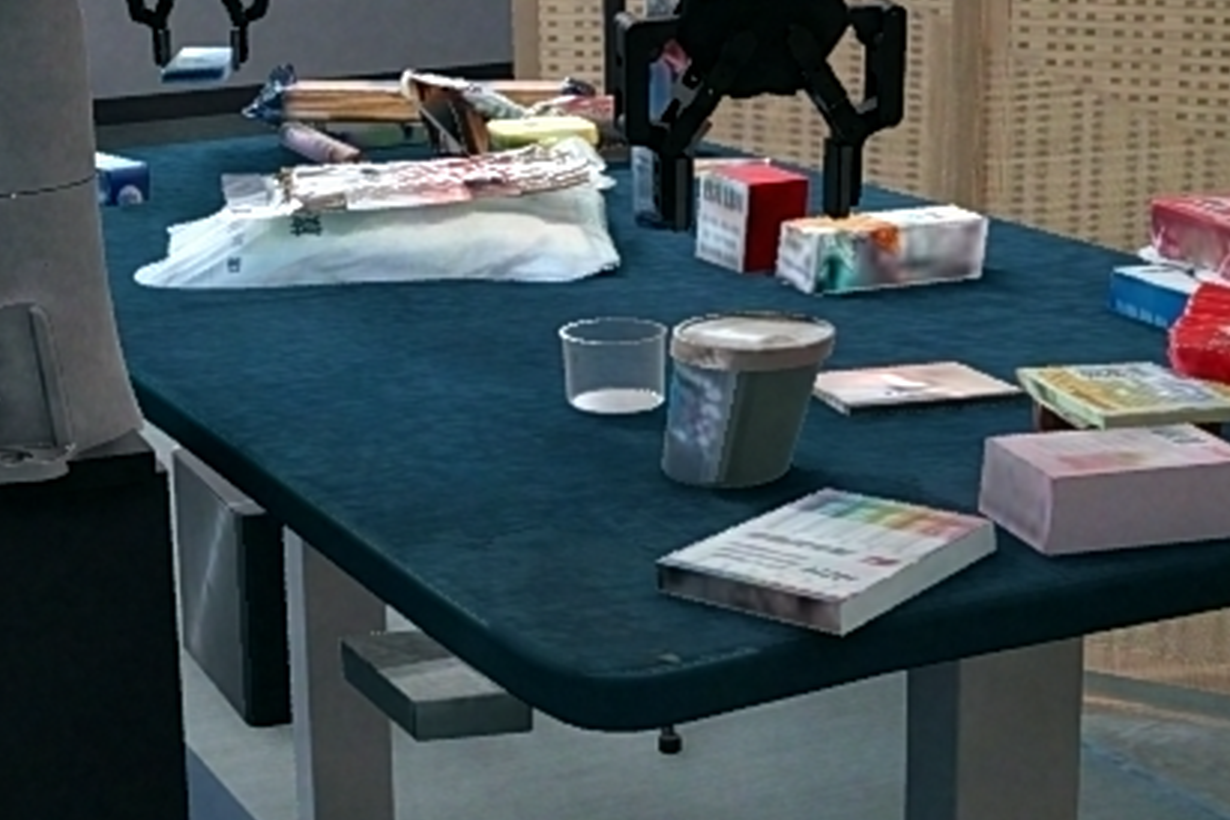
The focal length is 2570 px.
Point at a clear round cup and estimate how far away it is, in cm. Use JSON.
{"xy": [620, 366], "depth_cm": 140.4}
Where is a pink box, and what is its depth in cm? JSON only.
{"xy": [1120, 474], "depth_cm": 115.3}
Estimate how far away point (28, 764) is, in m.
1.37
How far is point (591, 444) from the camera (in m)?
1.36
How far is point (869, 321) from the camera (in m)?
1.61
